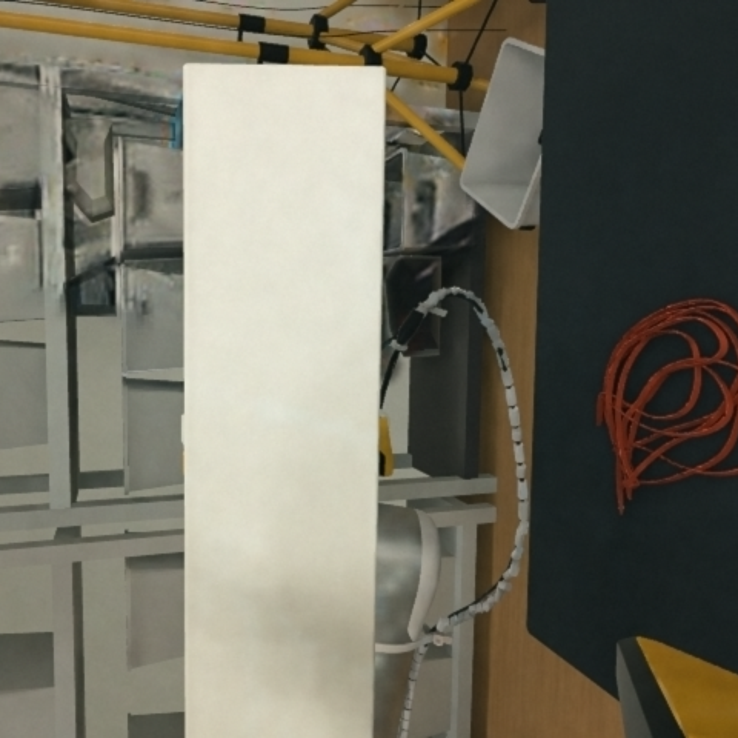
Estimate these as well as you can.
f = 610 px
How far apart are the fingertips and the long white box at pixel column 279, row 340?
89 mm
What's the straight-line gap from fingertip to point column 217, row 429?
78 mm
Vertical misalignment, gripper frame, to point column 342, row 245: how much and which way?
up by 85 mm
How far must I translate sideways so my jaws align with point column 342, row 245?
right by 15 mm
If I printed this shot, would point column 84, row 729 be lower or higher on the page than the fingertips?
lower
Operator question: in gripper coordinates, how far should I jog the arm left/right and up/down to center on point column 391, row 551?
right by 88 mm, down by 142 mm
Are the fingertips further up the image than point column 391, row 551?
no
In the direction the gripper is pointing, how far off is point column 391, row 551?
407 mm
